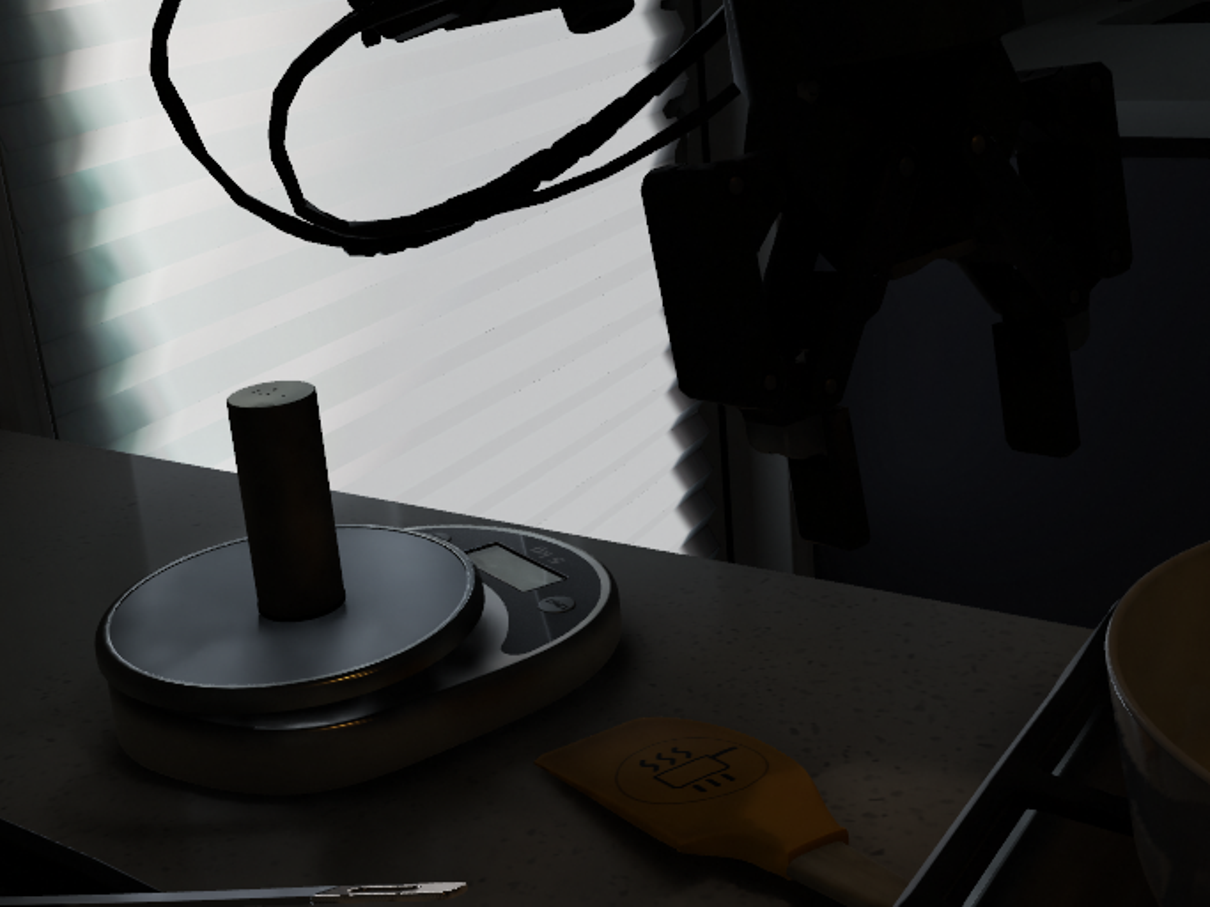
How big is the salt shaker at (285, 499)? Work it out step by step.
Actual size ≈ 8.7 cm
Opposite edges: (269, 381), (303, 621)
Size in the image = √((303 − 269)² + (621 − 381)²) = 242 px
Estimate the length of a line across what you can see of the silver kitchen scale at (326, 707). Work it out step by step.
Actual size ≈ 19.0 cm
Opposite edges: (109, 696), (619, 602)
Size in the image = √((619 − 109)² + (696 − 602)²) = 519 px
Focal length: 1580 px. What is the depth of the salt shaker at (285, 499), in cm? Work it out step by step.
Distance = focal length × actual size ÷ size in the image = 1580 × 8.7 ÷ 242 = 56.8 cm
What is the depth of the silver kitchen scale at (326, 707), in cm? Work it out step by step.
Distance = focal length × actual size ÷ size in the image = 1580 × 19.0 ÷ 519 = 57.8 cm
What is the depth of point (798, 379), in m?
0.387
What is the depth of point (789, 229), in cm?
40.8
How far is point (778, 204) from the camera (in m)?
0.372
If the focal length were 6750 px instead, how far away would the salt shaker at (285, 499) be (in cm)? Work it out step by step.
Distance = focal length × actual size ÷ size in the image = 6750 × 8.7 ÷ 242 = 242.7 cm
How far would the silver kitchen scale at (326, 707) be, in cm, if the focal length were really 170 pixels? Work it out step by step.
Distance = focal length × actual size ÷ size in the image = 170 × 19.0 ÷ 519 = 6.2 cm
